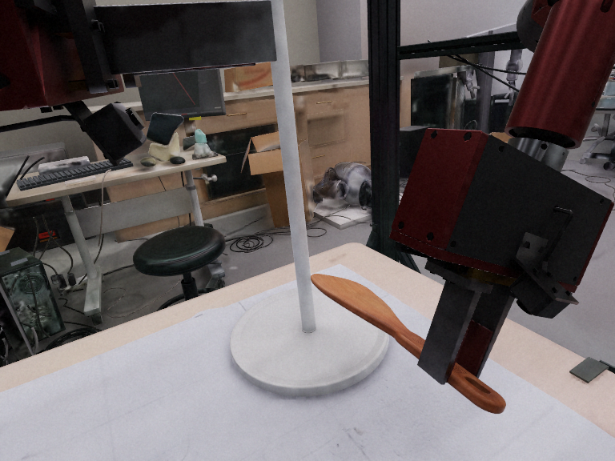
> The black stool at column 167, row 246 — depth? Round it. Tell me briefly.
Roughly 131cm.
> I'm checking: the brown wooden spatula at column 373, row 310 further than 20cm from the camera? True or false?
true
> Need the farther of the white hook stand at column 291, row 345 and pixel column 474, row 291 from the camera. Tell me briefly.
The white hook stand at column 291, row 345 is more distant.
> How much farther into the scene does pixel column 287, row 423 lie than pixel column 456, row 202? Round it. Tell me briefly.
18cm behind.
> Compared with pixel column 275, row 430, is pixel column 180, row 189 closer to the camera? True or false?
false
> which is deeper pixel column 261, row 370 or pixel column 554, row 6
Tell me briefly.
Probably pixel column 261, row 370.
